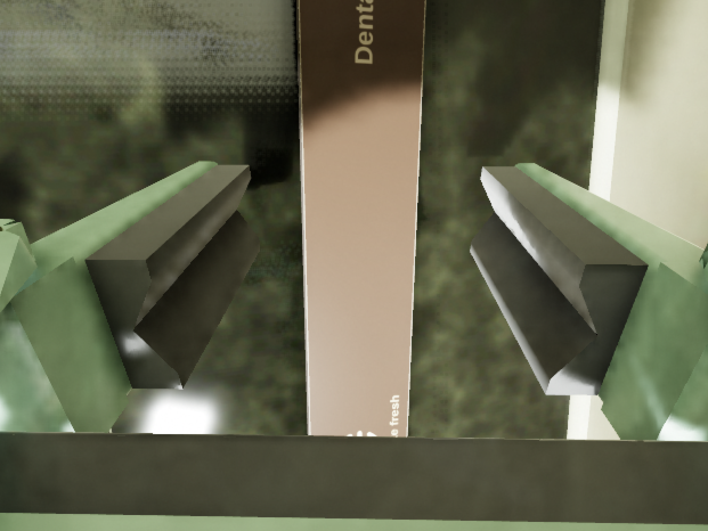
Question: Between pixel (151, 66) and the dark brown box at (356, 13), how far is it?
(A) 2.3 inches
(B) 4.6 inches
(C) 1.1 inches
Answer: A

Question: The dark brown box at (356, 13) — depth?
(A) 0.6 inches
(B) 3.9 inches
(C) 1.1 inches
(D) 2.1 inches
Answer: B

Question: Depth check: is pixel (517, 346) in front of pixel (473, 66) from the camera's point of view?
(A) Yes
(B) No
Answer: B

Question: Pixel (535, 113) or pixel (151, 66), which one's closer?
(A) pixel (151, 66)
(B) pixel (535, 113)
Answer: A

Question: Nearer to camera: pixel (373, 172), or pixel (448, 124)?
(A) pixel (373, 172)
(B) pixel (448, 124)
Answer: A

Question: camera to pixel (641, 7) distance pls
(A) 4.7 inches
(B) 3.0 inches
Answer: A

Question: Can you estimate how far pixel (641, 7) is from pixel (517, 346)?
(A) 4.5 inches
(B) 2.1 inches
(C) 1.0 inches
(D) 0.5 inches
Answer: A

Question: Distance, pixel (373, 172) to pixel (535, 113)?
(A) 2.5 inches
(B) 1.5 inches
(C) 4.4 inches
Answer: A

